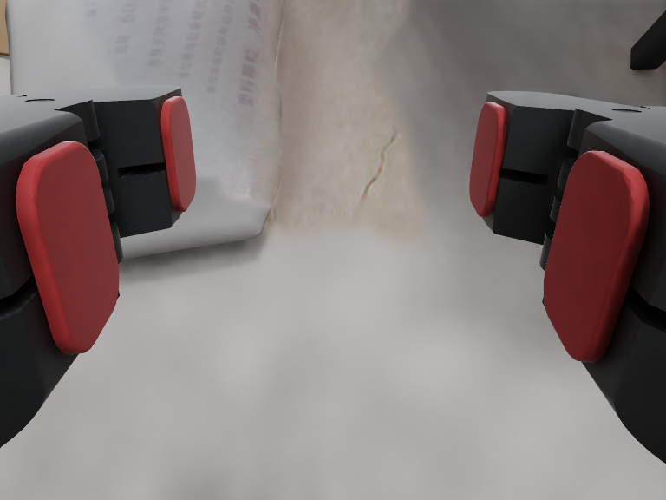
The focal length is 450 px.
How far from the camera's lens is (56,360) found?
7.2 cm

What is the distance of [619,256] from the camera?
0.213 ft

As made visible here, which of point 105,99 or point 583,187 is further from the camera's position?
point 105,99

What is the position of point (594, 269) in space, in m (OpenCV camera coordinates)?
(0.042, 0.003, 0.072)

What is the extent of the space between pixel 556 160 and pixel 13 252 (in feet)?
0.401

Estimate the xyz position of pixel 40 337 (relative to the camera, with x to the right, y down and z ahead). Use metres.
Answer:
(-0.044, 0.013, 0.067)

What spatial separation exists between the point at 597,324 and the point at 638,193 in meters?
0.021

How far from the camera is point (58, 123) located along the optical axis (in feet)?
0.256

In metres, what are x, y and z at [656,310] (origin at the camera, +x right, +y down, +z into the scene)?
(0.048, 0.009, 0.065)

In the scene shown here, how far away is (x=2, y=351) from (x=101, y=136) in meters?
0.073

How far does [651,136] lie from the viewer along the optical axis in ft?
0.237

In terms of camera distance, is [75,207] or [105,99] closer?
[75,207]

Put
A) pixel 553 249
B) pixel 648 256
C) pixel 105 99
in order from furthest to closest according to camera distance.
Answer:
pixel 105 99 > pixel 553 249 > pixel 648 256

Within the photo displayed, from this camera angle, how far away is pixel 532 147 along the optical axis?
123 millimetres

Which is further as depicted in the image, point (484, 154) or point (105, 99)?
point (484, 154)

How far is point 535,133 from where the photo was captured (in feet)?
0.397

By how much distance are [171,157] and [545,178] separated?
0.351 ft

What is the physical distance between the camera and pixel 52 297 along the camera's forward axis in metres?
0.068

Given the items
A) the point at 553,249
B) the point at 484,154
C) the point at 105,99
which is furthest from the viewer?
the point at 484,154

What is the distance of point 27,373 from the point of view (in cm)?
6.5

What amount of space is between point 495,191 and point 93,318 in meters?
0.111

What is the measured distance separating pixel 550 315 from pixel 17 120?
0.105m

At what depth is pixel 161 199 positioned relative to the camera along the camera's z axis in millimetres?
132
